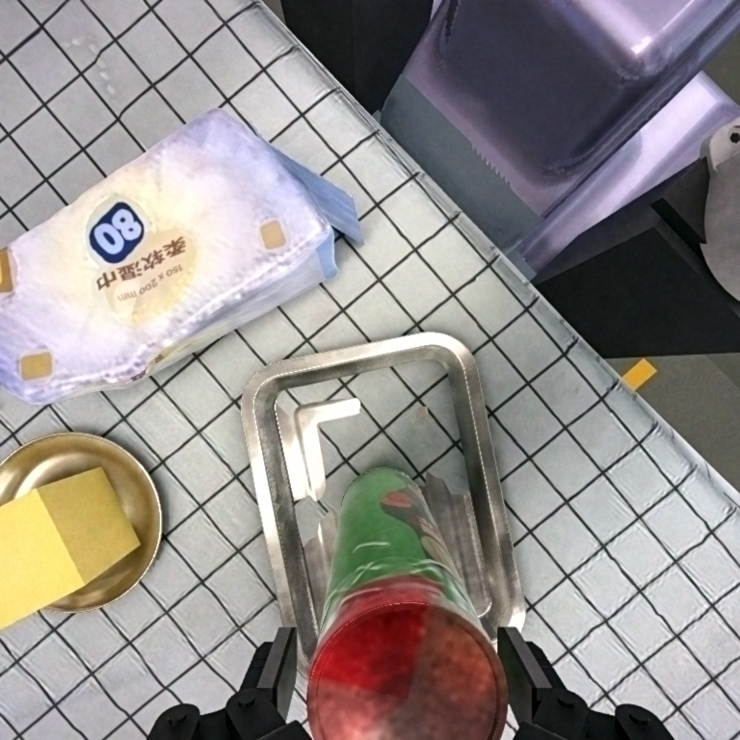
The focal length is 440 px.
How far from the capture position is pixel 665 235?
35.6cm

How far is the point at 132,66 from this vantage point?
1.136 feet

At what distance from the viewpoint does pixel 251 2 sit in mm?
347

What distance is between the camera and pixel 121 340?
0.254m

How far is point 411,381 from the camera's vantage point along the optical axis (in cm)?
34.9

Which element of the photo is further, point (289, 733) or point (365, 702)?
point (365, 702)

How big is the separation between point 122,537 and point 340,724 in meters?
0.253

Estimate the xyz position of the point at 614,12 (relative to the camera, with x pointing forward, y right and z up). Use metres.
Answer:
(0.327, 0.183, 0.268)

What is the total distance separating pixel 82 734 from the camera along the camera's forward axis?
1.145ft

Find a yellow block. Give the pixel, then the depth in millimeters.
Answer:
(86, 538), 296 millimeters

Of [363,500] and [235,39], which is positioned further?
[235,39]

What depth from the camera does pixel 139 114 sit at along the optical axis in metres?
0.347

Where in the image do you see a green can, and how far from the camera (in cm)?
[383,553], 18.8 cm

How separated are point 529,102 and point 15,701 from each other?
2.285 ft

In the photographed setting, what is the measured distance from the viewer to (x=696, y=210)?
0.340 metres

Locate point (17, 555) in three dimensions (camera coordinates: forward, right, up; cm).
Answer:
(27.6, -22.3, -11.7)

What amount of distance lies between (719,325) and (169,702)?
0.558m

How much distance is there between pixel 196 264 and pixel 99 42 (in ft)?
0.820

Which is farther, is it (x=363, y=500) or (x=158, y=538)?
(x=158, y=538)
